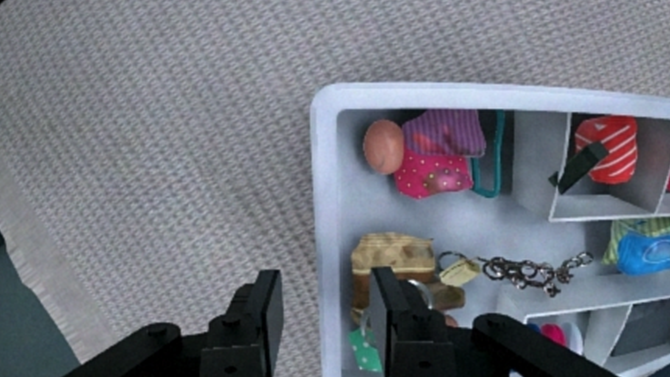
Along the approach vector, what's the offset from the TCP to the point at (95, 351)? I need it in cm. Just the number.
24.6

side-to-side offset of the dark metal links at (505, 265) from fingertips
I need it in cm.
6.9 to the right

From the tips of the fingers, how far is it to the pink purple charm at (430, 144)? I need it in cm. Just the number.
7.5

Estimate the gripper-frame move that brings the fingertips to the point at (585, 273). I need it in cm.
13.6 to the right; 1.6 down; 5.7 forward

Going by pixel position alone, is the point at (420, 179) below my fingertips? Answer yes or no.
No

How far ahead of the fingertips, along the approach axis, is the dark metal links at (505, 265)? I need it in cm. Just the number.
1.5

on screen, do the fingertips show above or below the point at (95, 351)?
Above

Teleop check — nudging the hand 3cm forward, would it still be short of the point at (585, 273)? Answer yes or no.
Yes

